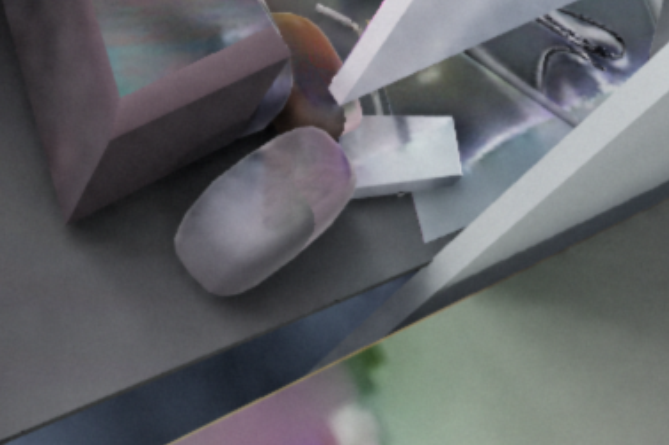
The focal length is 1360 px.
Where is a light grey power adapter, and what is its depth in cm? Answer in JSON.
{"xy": [400, 151], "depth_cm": 96.8}
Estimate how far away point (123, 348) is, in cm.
83.0
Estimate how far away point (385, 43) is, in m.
0.862
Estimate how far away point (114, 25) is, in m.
0.766
